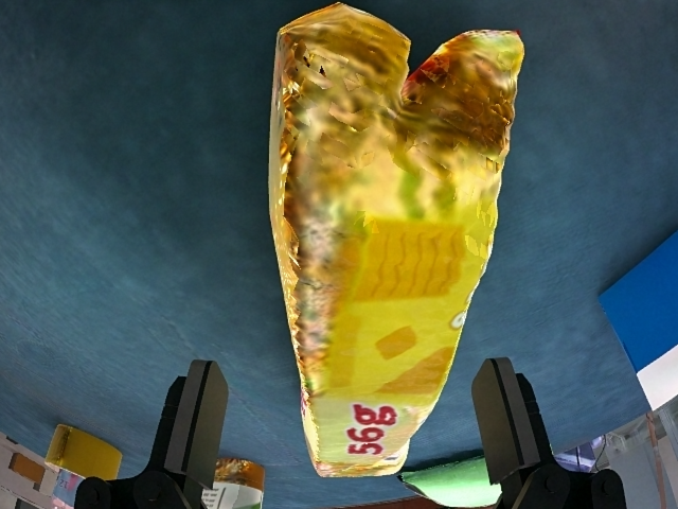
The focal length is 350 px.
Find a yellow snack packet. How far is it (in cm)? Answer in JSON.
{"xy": [363, 192], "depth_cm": 5.2}
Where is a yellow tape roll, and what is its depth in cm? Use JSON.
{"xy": [86, 448], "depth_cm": 27.8}
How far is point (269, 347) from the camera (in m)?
0.166
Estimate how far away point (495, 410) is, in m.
0.091
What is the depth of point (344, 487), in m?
0.358
